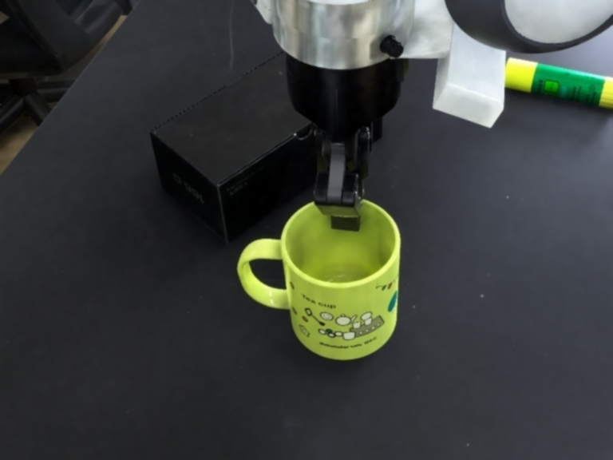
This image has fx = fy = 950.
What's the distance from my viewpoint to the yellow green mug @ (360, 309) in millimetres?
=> Roughly 677 mm.
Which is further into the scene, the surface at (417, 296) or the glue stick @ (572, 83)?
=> The more distant is the glue stick @ (572, 83).
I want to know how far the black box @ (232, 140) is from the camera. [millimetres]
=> It's 839 mm away.
